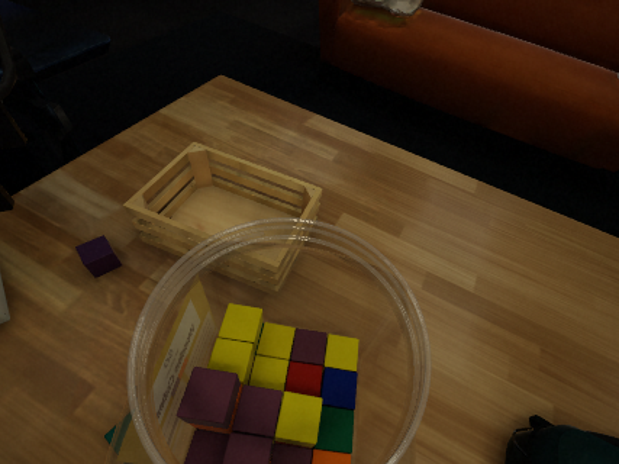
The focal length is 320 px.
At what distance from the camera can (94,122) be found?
1585 mm

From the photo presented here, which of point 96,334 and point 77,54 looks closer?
point 96,334

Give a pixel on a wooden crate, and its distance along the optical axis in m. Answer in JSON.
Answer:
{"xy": [226, 206], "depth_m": 0.392}

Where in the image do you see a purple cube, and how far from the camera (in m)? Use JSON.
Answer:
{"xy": [96, 258], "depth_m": 0.310}

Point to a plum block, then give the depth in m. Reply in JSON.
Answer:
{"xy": [200, 402], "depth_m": 0.175}

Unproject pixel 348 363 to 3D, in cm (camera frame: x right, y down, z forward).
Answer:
(3.1, 10.0, 24.2)

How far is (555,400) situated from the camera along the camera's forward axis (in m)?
0.286

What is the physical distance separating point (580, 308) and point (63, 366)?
20.51 inches

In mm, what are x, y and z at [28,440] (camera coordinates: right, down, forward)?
(-202, 151, 246)

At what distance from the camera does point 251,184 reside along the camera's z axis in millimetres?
381

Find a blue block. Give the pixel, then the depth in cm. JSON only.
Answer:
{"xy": [335, 395], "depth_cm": 22.8}

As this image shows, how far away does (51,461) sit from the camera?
239mm

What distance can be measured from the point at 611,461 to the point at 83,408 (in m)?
0.380

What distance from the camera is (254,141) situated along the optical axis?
0.478 metres

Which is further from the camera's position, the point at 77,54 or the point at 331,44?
the point at 331,44

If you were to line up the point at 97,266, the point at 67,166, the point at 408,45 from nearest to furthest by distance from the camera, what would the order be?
the point at 97,266 → the point at 67,166 → the point at 408,45

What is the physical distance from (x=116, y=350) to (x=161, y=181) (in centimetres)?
16.3

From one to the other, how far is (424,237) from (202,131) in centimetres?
34.9

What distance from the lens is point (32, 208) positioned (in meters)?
0.371

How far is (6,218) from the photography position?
1.182ft

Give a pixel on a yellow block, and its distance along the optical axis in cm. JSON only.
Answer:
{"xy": [274, 345], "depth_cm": 24.6}

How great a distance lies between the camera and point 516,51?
1.465 meters
